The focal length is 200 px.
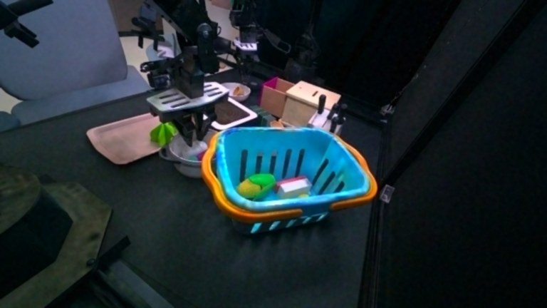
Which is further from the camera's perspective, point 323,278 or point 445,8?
point 445,8

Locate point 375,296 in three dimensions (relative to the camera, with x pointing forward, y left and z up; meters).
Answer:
(0.304, -0.152, -0.212)

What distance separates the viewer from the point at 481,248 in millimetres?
188

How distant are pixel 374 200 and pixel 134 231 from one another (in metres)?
0.484

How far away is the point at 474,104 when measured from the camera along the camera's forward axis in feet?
1.024

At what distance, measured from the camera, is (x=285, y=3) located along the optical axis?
3.049 feet

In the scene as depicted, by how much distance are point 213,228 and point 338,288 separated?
0.734 ft

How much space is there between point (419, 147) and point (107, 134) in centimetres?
67.3

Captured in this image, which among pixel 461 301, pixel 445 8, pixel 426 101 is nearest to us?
pixel 461 301

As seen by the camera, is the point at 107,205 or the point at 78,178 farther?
the point at 78,178

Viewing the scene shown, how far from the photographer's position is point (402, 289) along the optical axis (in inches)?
10.49

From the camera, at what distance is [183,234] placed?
0.334 metres

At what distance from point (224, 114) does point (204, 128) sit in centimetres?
16.3

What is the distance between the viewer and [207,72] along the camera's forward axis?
0.337 meters

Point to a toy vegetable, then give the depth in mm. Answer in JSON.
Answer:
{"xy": [261, 180], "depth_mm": 397}

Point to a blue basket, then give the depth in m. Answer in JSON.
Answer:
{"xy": [362, 182], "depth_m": 0.334}

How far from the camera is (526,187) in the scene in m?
0.174

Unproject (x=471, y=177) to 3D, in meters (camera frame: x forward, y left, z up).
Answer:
(0.245, -0.237, -0.028)

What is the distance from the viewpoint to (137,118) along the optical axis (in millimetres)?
521
